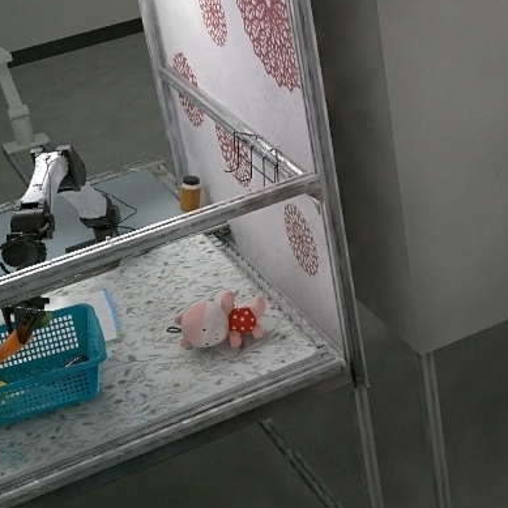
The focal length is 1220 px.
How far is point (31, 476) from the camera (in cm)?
238.5
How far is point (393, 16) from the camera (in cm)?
238.4
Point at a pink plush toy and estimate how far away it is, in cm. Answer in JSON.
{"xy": [209, 316], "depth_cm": 266.0}
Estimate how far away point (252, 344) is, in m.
2.69
